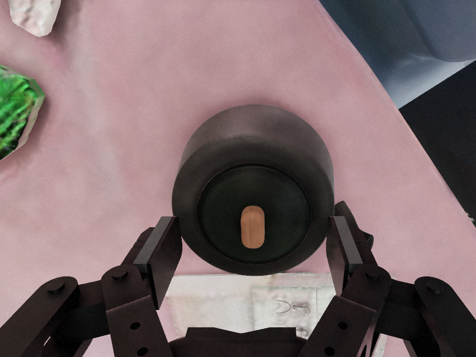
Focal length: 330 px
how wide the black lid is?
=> 5.9 centimetres.
